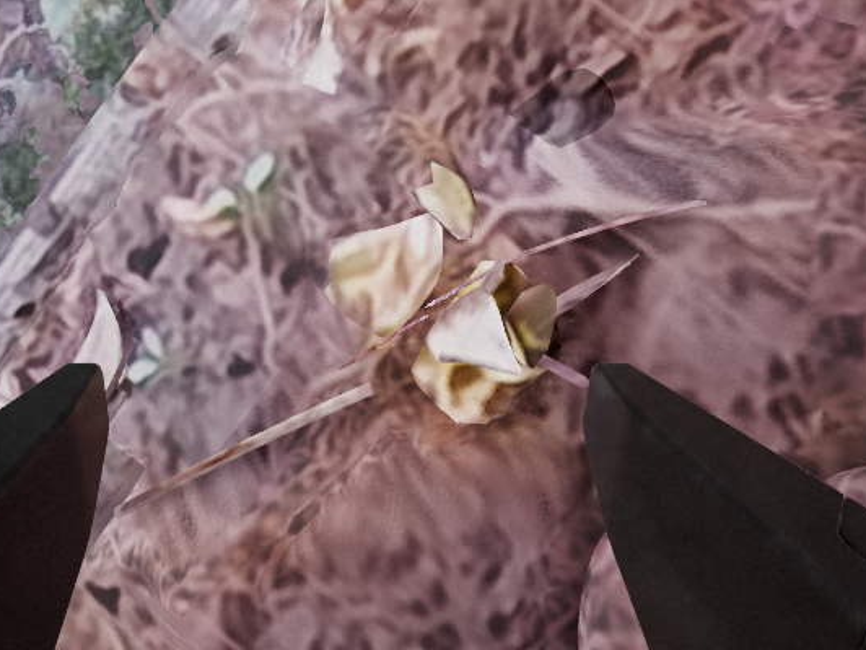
[request] For the dry twig at (249, 445), give the up-or-down offset from the gripper's boresight in the wrist image.
(1) down by 9 cm
(2) up by 9 cm
[reply] (1) down by 9 cm
[request] What side-to-side motion aligns the claw with the dry twig at (249, 445)?
(1) right by 2 cm
(2) left by 2 cm
[reply] (2) left by 2 cm
[request] State whether the dried cream leaf at (383, 295) appears left or right of the gripper.
(1) right
(2) left
[reply] (1) right
[request] Would a 14 cm advance of the TCP along its approach vector fall short of the dry twig at (249, 445)?
(1) Yes
(2) No
[reply] (2) No
[request] How far is the dried cream leaf at (383, 295) in front of your fingers, counting only the gripper's forward direction?
(1) 25 cm
(2) 104 cm
(3) 13 cm
(4) 51 cm
[reply] (3) 13 cm
[request] For the surface at (850, 184), what's the left/right correction for the gripper?
(1) left by 10 cm
(2) right by 10 cm
[reply] (2) right by 10 cm
[request] The dried leaf at (461, 206): left or right of the hand?
(1) right
(2) left
[reply] (1) right
[request] Measure the gap from the fingertips to the dried arched leaf at (337, 23).
(1) 9 cm
(2) 4 cm
(3) 19 cm
[reply] (3) 19 cm
